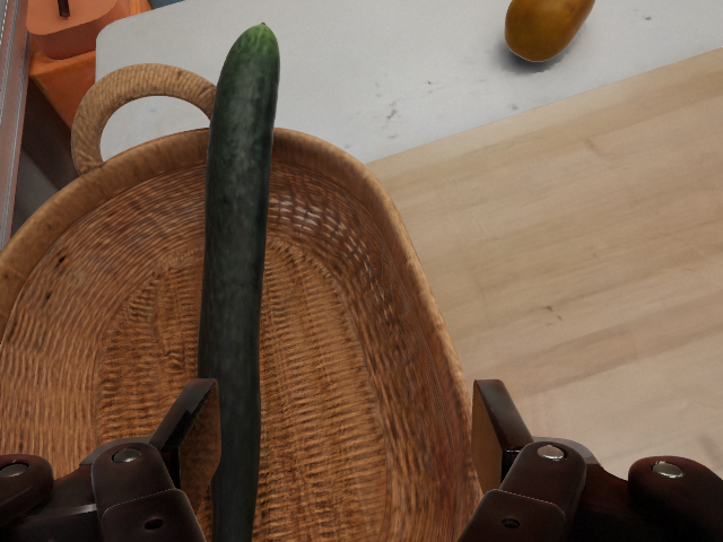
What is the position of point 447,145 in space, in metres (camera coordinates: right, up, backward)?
(0.067, 0.098, -0.496)

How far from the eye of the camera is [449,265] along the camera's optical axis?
17.16 inches

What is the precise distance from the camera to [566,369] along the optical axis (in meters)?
0.383

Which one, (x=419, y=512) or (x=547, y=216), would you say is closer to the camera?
(x=419, y=512)

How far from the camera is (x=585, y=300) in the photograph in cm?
40.5

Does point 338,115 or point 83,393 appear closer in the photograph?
point 83,393

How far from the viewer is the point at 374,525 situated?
1.127ft

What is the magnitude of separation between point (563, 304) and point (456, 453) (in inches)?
5.84

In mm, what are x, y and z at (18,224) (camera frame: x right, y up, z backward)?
(-453, 62, -845)

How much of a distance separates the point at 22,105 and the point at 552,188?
676 millimetres

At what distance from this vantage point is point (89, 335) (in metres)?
0.437

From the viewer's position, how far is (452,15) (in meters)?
0.614

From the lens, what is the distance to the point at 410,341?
374 mm

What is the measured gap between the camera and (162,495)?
97mm

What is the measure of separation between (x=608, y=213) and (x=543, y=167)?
5.9cm

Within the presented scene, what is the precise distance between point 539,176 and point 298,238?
18.0 cm

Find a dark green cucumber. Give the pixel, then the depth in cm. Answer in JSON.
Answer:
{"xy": [241, 182], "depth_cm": 37.7}
